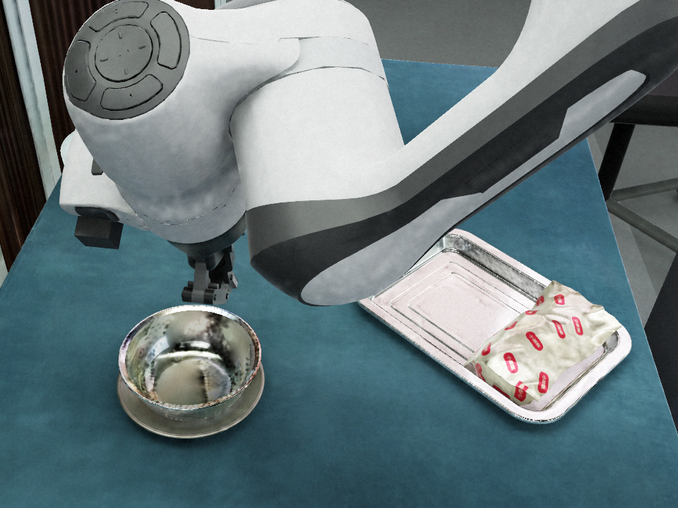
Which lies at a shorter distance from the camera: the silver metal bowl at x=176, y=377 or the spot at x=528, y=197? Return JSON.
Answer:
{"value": "silver metal bowl at x=176, y=377"}
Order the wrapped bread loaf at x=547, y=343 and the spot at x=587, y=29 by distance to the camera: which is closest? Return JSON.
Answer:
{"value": "spot at x=587, y=29"}
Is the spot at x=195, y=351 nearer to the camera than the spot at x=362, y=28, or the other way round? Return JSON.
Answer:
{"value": "spot at x=362, y=28"}
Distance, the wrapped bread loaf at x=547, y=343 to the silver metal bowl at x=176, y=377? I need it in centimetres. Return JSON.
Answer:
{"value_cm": 35.0}
